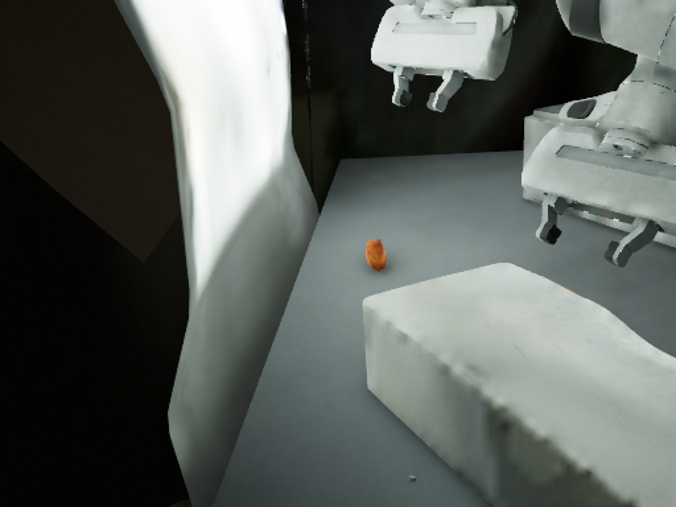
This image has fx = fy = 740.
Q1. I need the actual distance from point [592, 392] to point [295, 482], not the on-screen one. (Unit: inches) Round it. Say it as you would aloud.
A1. Eight inches.

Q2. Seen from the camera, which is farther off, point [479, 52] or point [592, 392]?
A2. Point [479, 52].

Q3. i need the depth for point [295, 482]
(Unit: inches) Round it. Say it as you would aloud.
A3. Twenty inches.

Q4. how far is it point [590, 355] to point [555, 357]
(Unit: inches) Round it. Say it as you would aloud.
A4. One inch.

